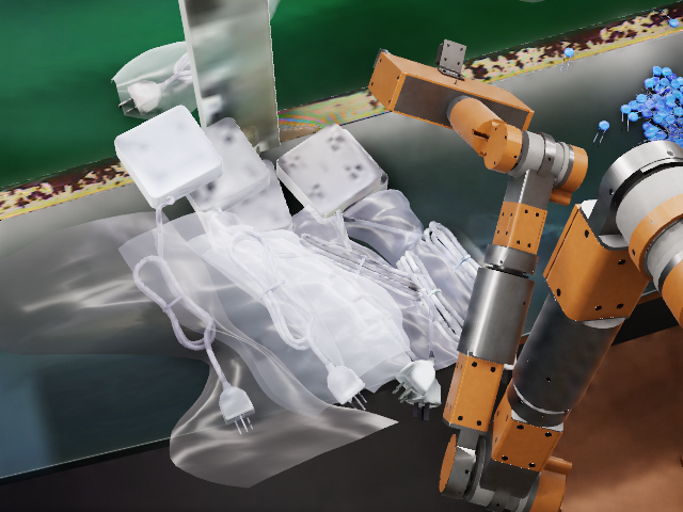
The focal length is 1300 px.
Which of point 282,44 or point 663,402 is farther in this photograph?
point 663,402

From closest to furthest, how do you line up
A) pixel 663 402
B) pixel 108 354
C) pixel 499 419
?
pixel 499 419 < pixel 108 354 < pixel 663 402

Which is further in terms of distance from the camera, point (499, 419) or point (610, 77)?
point (610, 77)

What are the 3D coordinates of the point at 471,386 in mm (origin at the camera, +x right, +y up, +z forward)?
(124, -125, 1246)

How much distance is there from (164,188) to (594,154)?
1.754 ft

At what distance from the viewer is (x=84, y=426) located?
4.699 ft

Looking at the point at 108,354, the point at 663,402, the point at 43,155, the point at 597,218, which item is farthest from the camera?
the point at 663,402

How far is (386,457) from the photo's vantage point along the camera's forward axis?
2.185 meters

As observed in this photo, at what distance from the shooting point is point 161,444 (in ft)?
4.701

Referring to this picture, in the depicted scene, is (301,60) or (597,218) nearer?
(597,218)

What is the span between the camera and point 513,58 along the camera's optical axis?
1666 millimetres

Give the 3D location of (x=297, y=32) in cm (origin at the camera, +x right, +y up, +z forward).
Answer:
(-5.8, 29.1, 169.3)

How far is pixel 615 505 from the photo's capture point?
6.126 ft

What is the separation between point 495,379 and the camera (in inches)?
49.11

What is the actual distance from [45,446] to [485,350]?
0.507 metres

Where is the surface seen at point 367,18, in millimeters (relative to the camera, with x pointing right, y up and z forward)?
(34, 310, 1704)

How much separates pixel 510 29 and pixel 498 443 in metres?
0.687

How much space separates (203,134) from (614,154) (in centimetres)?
50.8

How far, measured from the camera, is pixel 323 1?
1.717 metres

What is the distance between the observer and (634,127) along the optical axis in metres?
1.618

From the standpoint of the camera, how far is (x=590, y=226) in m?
1.031

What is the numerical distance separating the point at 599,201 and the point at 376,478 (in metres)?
1.231

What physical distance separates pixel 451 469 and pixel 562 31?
69.8 centimetres
